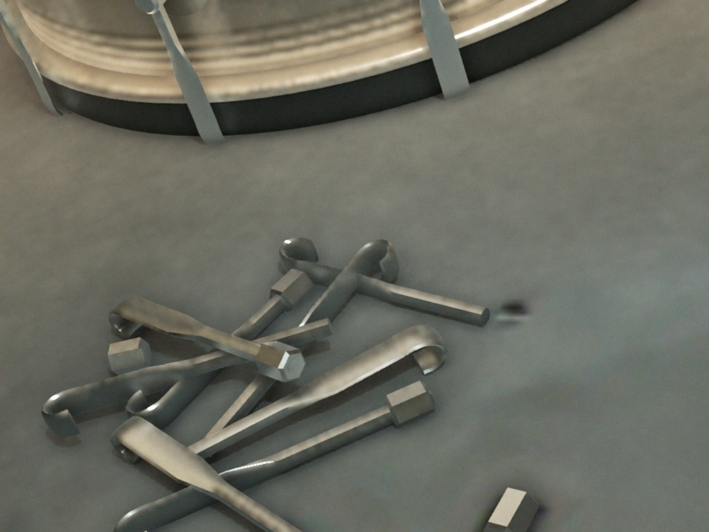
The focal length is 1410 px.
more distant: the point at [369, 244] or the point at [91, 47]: The point at [91, 47]
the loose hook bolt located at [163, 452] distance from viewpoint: 425 mm
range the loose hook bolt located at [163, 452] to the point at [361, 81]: 188 mm
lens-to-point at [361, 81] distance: 549 mm
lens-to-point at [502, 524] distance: 368 mm
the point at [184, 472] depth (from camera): 417 mm
